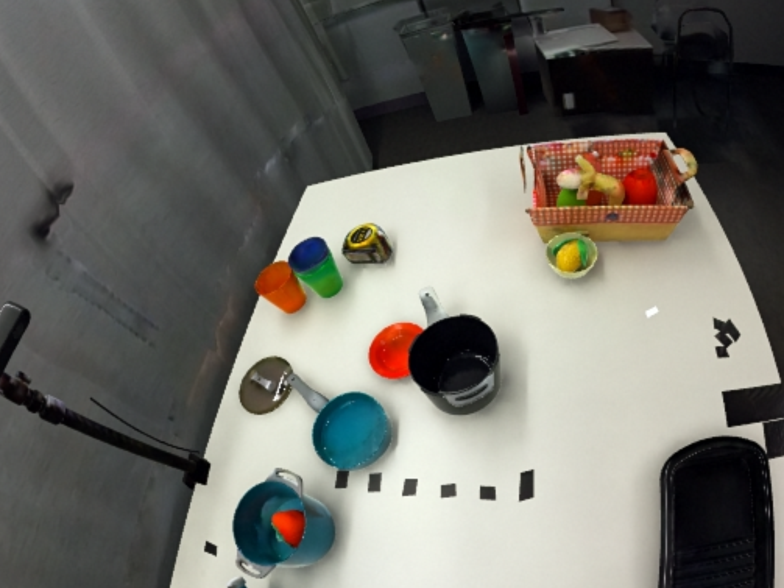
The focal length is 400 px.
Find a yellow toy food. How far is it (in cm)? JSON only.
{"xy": [566, 250], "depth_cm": 54.2}
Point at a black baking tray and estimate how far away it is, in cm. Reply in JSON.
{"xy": [734, 562], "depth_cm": 24.9}
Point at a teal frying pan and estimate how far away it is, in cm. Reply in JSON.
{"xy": [343, 437], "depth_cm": 54.7}
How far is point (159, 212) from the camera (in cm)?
88.4
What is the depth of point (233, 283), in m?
1.147
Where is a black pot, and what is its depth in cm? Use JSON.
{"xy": [454, 357], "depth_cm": 56.1}
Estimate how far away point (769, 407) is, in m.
0.328
